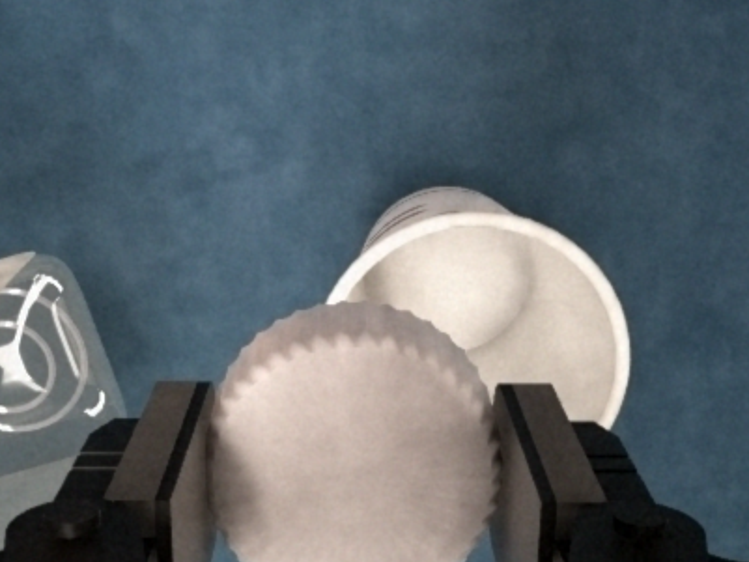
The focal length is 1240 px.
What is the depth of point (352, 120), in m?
0.360
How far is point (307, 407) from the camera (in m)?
0.144
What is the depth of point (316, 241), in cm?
37.2
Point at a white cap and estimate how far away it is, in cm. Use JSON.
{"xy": [335, 473], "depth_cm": 14.7}
